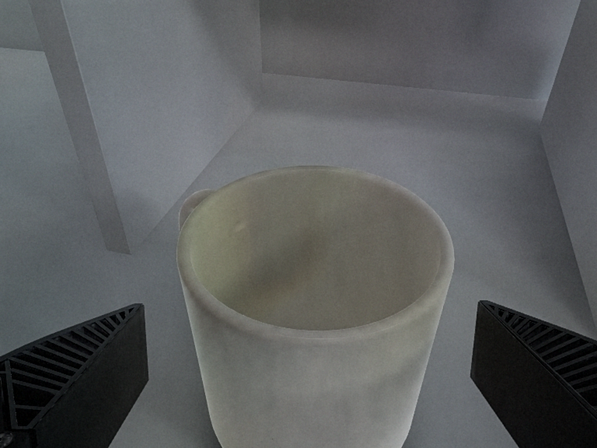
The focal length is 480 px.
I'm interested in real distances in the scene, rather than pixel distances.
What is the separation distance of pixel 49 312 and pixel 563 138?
0.348m

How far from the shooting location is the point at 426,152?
38.4 cm

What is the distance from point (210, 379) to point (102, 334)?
0.116 ft

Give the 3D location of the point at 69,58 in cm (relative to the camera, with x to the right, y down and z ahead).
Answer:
(-10.3, -7.4, 21.5)

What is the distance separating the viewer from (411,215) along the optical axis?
0.532 feet

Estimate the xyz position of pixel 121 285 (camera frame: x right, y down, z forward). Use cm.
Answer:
(-9.8, 3.4, 26.4)

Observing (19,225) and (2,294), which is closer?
(2,294)

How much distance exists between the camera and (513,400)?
4.93 inches

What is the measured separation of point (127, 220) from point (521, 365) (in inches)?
8.69

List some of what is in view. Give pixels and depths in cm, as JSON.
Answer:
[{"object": "cream cup", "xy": [325, 327], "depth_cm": 22.4}]

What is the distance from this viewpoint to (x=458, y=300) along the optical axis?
0.255 m

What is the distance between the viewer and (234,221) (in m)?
0.173

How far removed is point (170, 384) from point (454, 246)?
0.179 m

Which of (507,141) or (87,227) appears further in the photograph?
(507,141)

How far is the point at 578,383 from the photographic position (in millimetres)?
105

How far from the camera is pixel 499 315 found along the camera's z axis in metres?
0.144

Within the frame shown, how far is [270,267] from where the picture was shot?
0.199 meters

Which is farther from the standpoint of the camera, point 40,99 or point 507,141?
point 40,99
